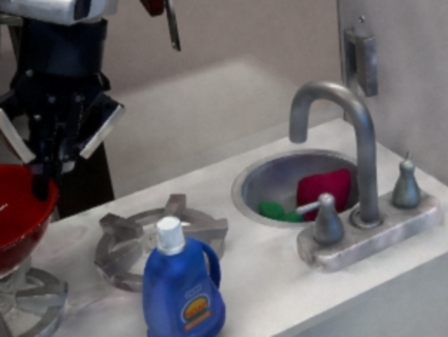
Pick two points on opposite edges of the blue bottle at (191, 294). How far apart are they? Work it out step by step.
Real span ≈ 6.7 cm
Edges: (142, 301), (219, 291)
Apparent span = √((219 − 142)² + (301 − 291)²) = 78 px
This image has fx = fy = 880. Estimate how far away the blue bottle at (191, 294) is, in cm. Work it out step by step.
Distance from the camera = focal length × real span / apparent span = 880 × 6.7 / 78 = 75.6 cm
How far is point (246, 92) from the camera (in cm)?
220.7
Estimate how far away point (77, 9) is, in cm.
70.6
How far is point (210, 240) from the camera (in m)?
0.894
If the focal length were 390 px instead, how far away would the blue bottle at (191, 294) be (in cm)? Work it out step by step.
Distance from the camera = focal length × real span / apparent span = 390 × 6.7 / 78 = 33.5 cm
